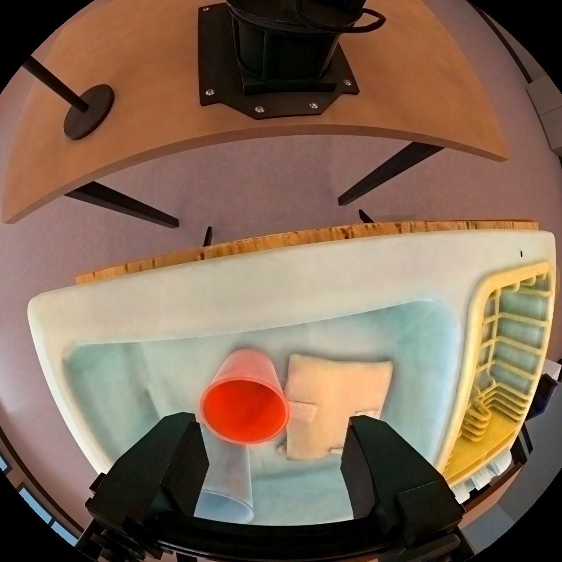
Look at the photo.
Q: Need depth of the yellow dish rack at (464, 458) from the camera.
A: Looks like 110 mm.
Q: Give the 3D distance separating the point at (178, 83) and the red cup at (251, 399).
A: Around 292 mm, point to point.
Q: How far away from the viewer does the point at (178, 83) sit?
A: Estimated at 160 mm.
